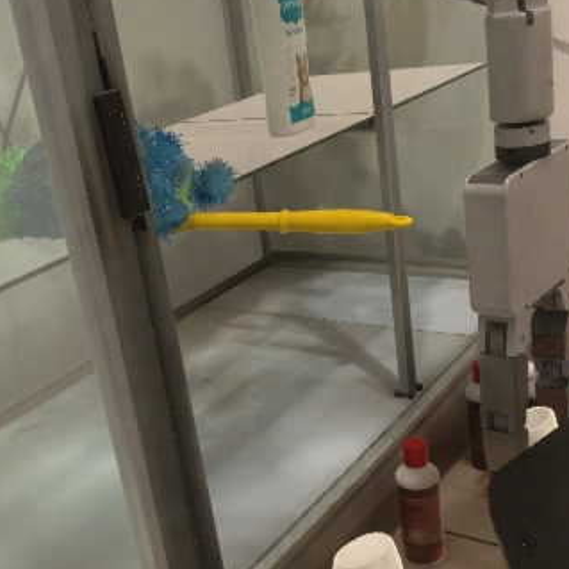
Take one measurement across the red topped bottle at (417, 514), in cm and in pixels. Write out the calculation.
Actual span ≈ 4.7 cm
Opposite edges: (399, 516), (442, 512)
Apparent span = √((442 - 399)² + (516 - 512)²) = 43 px
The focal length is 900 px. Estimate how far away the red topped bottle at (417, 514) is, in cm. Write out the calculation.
Distance = focal length × actual span / apparent span = 900 × 4.7 / 43 = 98.4 cm
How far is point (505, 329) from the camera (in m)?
0.808
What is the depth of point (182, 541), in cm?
75.0
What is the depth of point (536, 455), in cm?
71.7
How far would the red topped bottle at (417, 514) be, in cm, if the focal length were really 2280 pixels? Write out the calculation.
Distance = focal length × actual span / apparent span = 2280 × 4.7 / 43 = 249.2 cm
